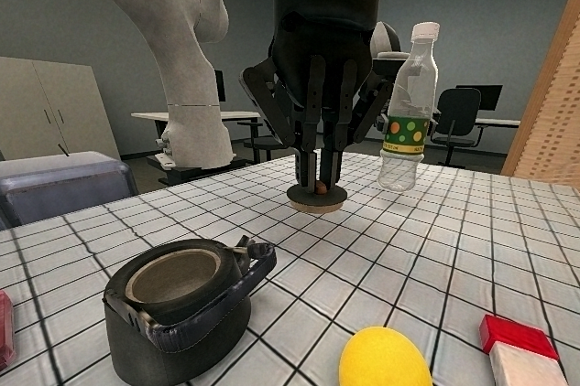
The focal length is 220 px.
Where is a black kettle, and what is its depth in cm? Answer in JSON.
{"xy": [182, 292], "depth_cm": 20.8}
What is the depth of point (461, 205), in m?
0.42
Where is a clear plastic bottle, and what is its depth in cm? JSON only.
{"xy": [411, 96], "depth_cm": 30.9}
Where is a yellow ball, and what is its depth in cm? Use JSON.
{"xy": [387, 370], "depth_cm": 11.2}
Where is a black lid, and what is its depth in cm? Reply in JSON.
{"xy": [299, 198], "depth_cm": 20.2}
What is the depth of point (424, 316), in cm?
19.8
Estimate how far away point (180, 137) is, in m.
0.51
